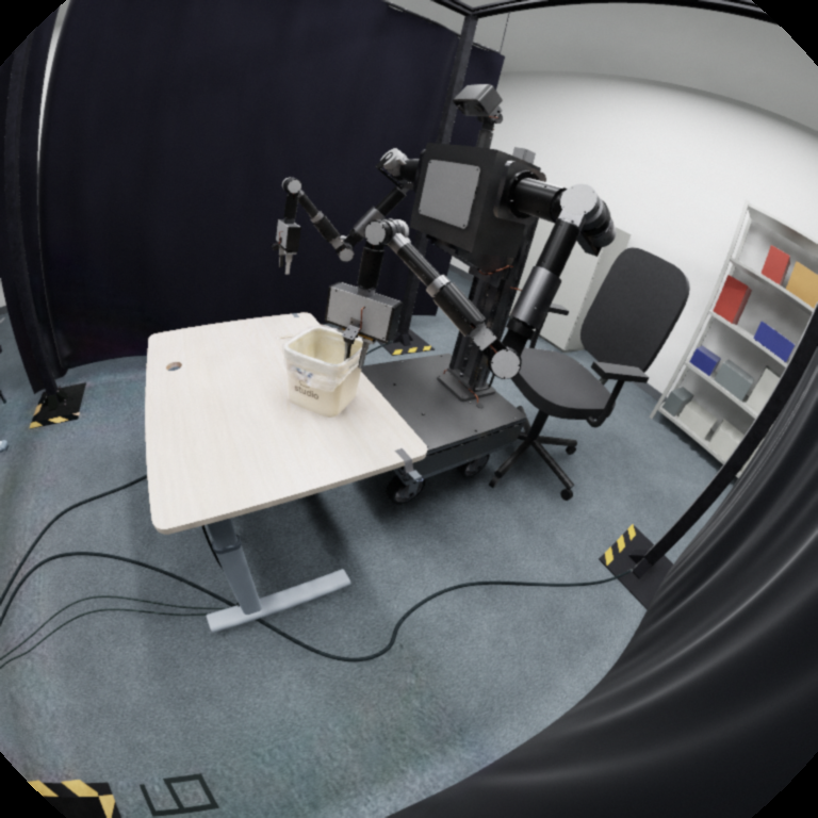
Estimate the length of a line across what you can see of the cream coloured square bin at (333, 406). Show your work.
Actual span ≈ 17.1 cm
Opposite edges: (287, 394), (356, 391)
Span in pixels = √((356 - 287)² + (394 - 391)²) = 69 px
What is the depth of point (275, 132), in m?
1.395
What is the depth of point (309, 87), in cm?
131.6
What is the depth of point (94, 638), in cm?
66.2
